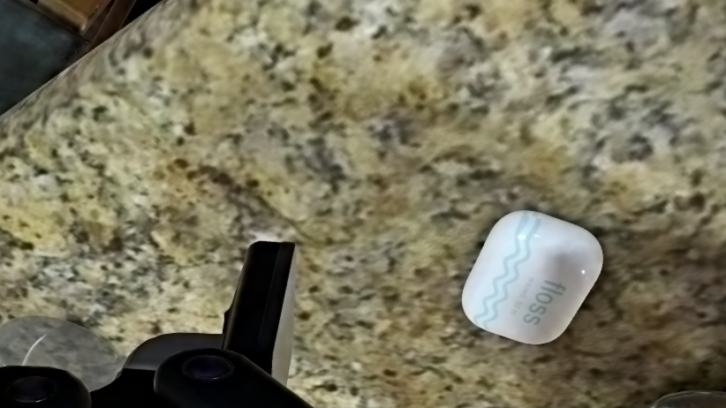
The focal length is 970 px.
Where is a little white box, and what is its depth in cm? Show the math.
Location: (553, 275)
Edge pixels: (480, 252), (581, 303)
Apparent size = √((581 - 480)² + (303 - 252)²) = 113 px
Actual size ≈ 4.4 cm
Depth = focal length · actual size / apparent size = 970 · 4.4 / 113 = 37.8 cm
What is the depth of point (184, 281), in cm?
42.4
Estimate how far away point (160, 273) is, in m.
0.42
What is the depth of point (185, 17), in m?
0.34
